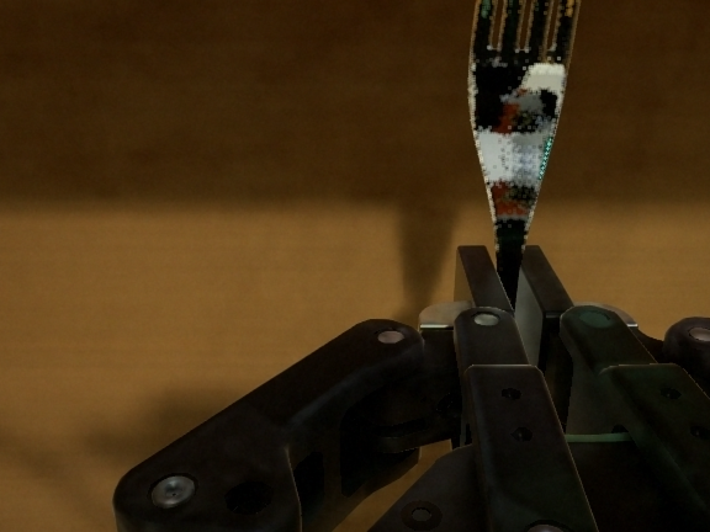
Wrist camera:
the metal fork at (508,78) z-depth - 15 centimetres.
the spot at pixel (597,83) range from camera - 23 centimetres.
depth reading for the spot at pixel (343,270) - 26 centimetres.
